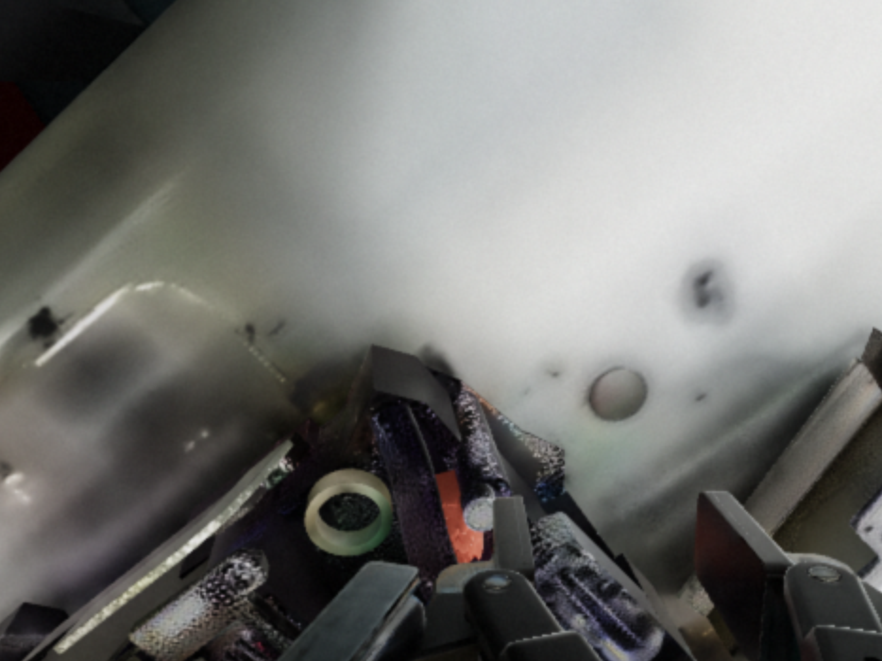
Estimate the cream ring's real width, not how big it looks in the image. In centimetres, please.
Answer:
3.2
